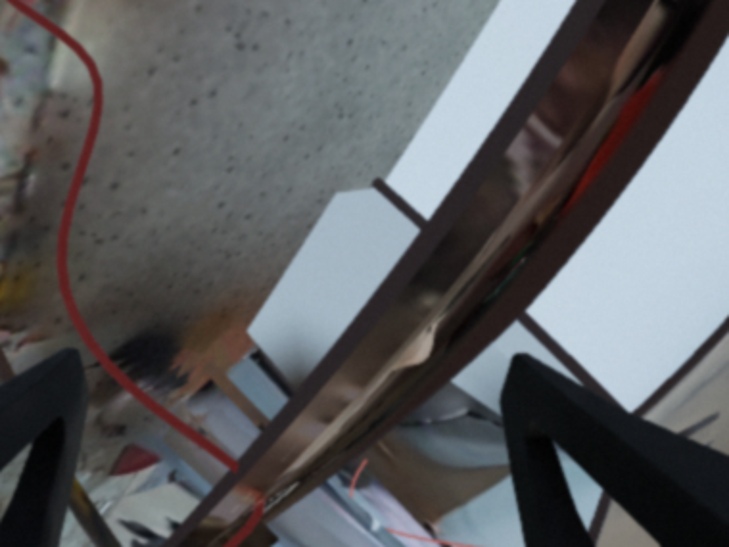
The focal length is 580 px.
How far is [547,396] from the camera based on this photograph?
0.101m

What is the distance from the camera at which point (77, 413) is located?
0.106m

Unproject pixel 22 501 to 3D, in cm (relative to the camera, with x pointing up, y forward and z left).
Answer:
(-4.5, 8.9, 6.1)

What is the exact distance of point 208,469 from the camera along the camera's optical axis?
1.554 metres

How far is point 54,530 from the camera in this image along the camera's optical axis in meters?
0.092

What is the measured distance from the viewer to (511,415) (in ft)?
0.386

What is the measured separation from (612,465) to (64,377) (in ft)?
0.315

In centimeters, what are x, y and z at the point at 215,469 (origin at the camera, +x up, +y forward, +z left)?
(-56.8, 155.3, 40.5)

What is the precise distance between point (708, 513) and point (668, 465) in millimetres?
12

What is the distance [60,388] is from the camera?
0.317 ft

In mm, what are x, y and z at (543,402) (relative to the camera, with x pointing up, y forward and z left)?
(-24, 102, -33)

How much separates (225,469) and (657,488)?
1635 mm

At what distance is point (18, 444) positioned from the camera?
0.260 ft

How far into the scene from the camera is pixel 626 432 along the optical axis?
0.261 ft

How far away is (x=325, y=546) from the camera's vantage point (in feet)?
4.920
